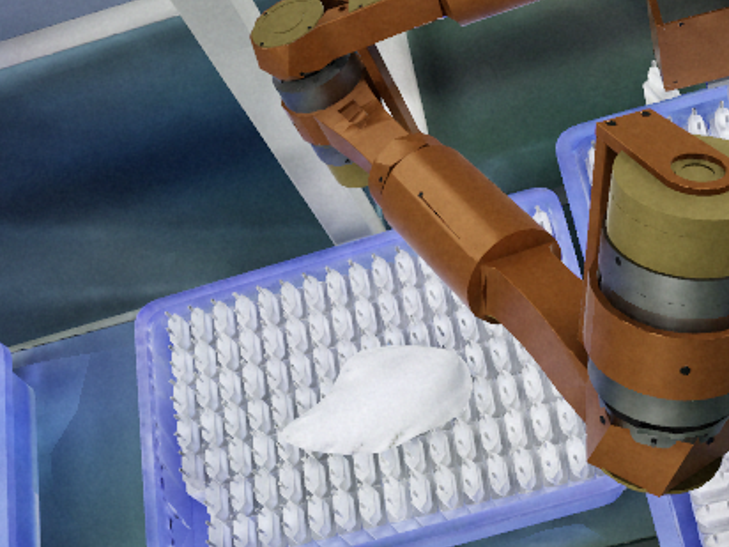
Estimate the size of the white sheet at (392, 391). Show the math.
Physical size: about 18.5 cm
Opposite edges: (287, 442), (461, 359)
Size in pixels = sqrt((461 - 287)^2 + (442 - 359)^2) = 193 px
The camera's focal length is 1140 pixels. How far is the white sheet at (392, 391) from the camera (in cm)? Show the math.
Distance = focal length * physical size / size in pixels = 1140 * 18.5 / 193 = 109.3 cm
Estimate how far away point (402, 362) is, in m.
1.048
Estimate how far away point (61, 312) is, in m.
1.316
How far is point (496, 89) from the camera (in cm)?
133.2
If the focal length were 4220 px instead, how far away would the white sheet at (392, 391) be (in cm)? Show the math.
Distance = focal length * physical size / size in pixels = 4220 * 18.5 / 193 = 404.5 cm
